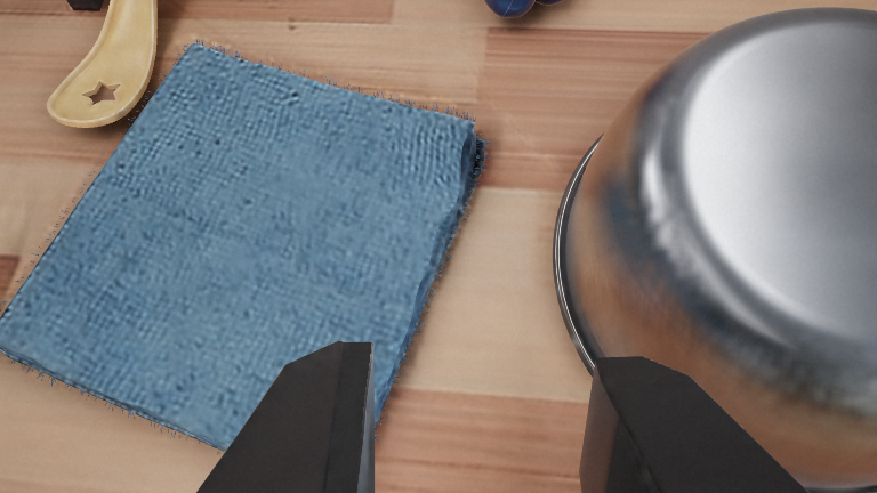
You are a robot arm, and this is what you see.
What is the separation between the fingertips and the yellow brush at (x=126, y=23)?
199 mm
How much further along its pointing direction must the tool tip go to reach the level of the blue cloth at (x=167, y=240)?
95 mm
How far to go forward till I'm level with pixel (x=80, y=357)?
70 mm
What distance lies between pixel (x=227, y=204) and the tips of the gripper?
123 mm
How much further along its pointing direction must the tool tip go to reach the level of pixel (x=61, y=283)?
89 mm
